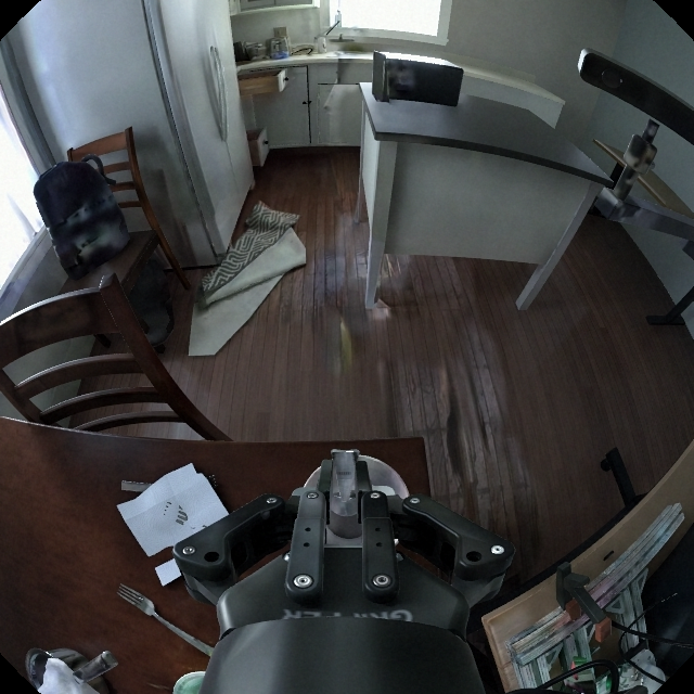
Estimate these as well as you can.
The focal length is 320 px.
Camera distance of the rucksack at pixel <98, 225>?
=> 0.960 metres
please estimate depth for the spot at <241, 431>
=> 1.210 metres
Please verify whether the lens is less than 0.7 metres from the white napkin at pixel <152, 540>. Yes or no?
=> yes
From the camera, how far is the chair at pixel <107, 309>?
=> 0.377 metres
how far away is the metal utensil at pixel <205, 648> from the rug at pixel <229, 304>
=> 1.471 metres
